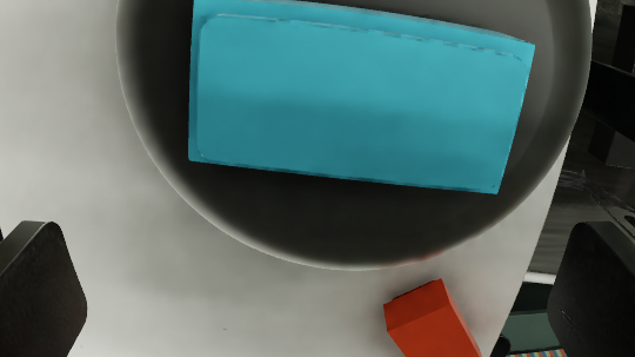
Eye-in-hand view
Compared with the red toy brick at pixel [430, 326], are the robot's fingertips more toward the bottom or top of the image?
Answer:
top
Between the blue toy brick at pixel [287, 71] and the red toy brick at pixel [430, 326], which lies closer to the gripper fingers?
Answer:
blue toy brick
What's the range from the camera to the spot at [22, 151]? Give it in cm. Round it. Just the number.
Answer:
18
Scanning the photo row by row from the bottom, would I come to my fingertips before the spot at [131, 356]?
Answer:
no
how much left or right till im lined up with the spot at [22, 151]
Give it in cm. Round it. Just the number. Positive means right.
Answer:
-15
